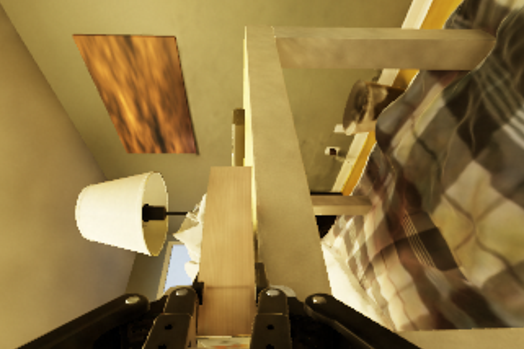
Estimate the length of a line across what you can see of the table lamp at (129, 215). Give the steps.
Physical size ≈ 18.7 cm
Endpoints: (122, 247), (140, 174)
Size in pixels = √((140 − 122)² + (247 − 174)²) = 75 px
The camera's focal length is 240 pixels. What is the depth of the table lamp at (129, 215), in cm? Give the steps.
Depth = focal length × physical size / size in pixels = 240 × 18.7 / 75 = 59.8 cm
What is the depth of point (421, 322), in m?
0.592
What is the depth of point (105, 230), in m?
0.587
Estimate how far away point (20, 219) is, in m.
1.495
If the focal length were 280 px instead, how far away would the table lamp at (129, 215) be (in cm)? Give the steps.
Depth = focal length × physical size / size in pixels = 280 × 18.7 / 75 = 69.8 cm
